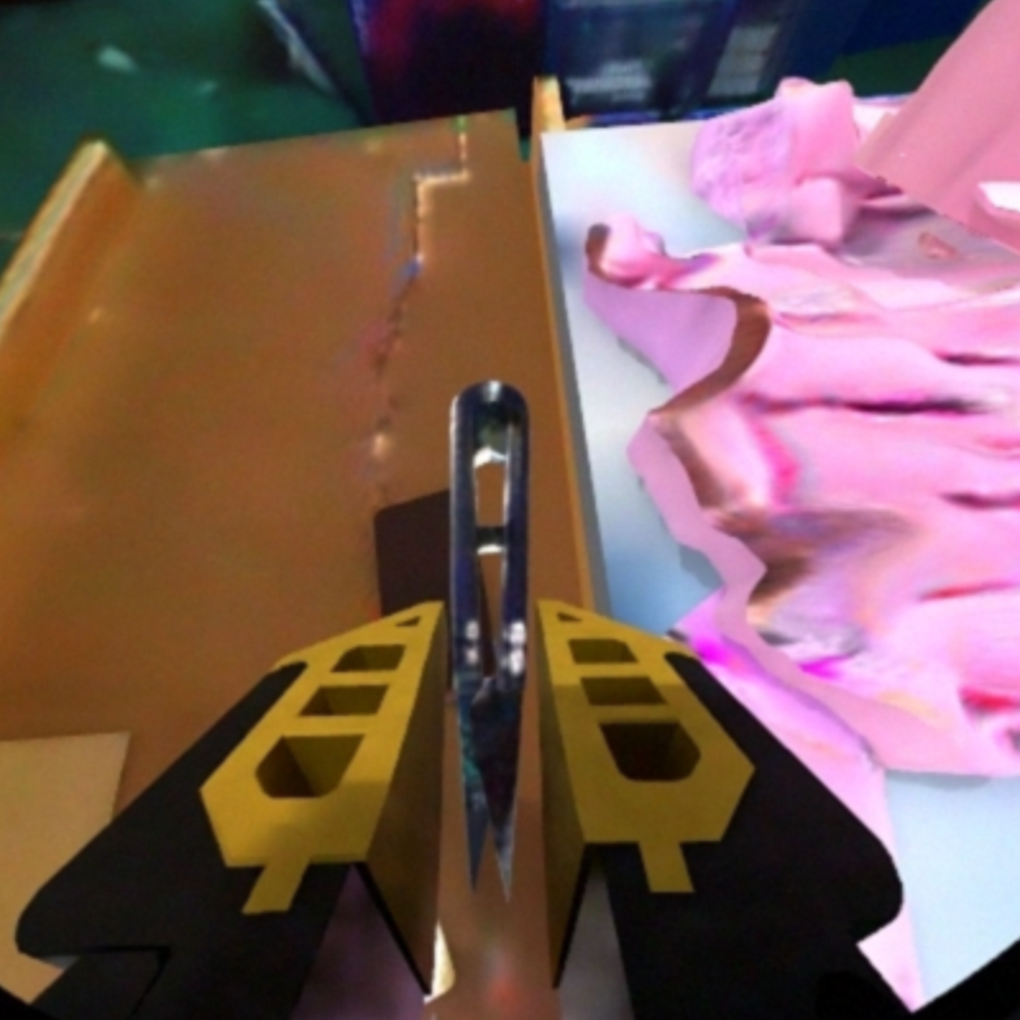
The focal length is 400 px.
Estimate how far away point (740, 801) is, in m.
0.040
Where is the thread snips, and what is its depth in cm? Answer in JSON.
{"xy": [492, 742], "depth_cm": 8.0}
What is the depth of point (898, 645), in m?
0.153
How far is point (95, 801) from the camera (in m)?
0.256
